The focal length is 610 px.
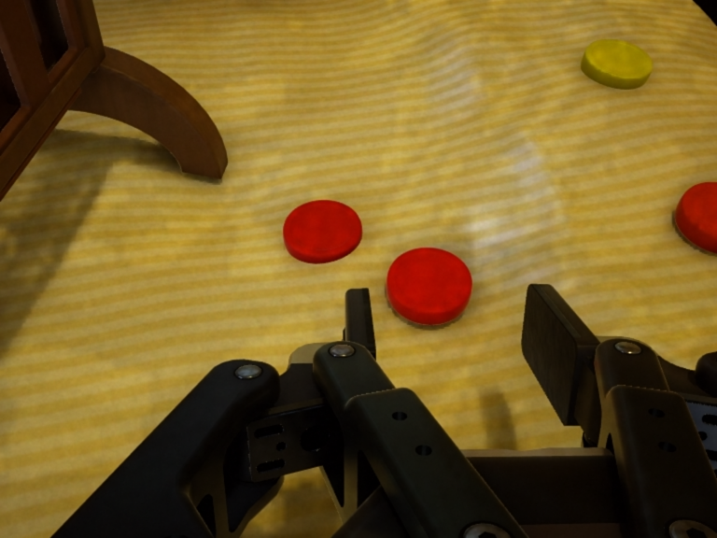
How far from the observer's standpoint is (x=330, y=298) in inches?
9.03

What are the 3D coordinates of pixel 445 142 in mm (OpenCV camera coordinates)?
(40, -58, 279)

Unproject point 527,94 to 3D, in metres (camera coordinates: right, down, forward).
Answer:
(0.079, -0.082, 0.289)

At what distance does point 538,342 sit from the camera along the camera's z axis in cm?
16.0

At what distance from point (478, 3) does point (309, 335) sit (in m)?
0.218

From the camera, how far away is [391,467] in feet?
0.282

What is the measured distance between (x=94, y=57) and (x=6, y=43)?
0.052 metres

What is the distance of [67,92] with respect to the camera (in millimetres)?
216

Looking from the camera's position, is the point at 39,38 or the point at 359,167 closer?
the point at 39,38

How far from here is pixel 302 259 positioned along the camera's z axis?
239 millimetres

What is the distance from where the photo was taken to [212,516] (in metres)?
0.102

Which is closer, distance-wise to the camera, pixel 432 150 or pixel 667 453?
pixel 667 453

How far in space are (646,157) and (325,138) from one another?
0.141 m

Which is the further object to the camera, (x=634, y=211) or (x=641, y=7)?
(x=641, y=7)

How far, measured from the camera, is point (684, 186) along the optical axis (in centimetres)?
25.3

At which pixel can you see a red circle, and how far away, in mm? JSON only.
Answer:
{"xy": [411, 290], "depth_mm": 226}

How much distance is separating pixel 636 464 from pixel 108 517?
7.3 centimetres

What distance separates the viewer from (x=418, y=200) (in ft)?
0.845
